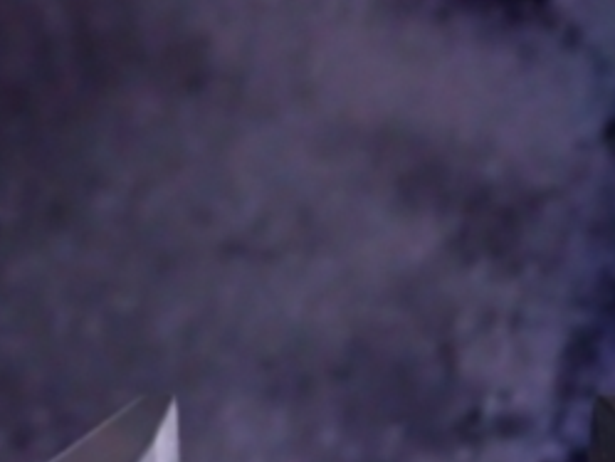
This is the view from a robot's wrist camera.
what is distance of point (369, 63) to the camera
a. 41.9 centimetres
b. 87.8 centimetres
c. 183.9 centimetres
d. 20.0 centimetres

d.

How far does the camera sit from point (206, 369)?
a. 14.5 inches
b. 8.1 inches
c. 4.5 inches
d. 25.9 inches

b.

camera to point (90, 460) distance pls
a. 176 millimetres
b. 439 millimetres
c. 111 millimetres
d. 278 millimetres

c.

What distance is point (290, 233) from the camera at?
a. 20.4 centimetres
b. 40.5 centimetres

a.

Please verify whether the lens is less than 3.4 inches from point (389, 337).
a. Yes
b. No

b.

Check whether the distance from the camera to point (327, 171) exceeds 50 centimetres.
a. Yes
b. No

b.

